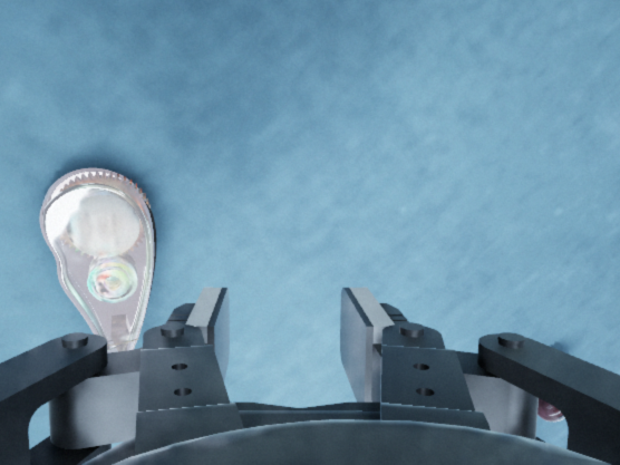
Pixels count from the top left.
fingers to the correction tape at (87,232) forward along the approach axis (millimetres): 57
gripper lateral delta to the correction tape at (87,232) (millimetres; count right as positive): -72
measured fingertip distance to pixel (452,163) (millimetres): 128
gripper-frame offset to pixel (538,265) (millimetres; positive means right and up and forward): 130, -11, 126
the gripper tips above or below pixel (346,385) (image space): above
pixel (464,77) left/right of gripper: right
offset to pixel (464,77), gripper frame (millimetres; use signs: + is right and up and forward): 74, 76, 82
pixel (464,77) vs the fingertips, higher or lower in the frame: higher
